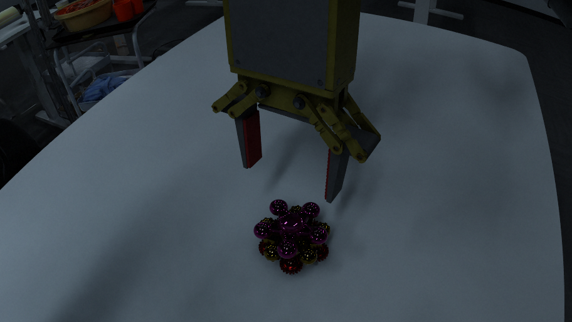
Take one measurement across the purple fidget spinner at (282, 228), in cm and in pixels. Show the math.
Actual size ≈ 6.7 cm
Edge pixels: (260, 239), (319, 212)
Size in pixels = sqrt((319 - 260)^2 + (239 - 212)^2) = 65 px
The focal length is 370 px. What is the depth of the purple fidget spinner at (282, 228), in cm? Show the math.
Distance = focal length * actual size / size in pixels = 370 * 6.7 / 65 = 38.1 cm
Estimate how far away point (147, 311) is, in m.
0.354
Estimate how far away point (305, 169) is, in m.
0.482
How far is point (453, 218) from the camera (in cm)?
41.3
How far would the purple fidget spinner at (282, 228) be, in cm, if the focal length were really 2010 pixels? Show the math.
Distance = focal length * actual size / size in pixels = 2010 * 6.7 / 65 = 207.2 cm
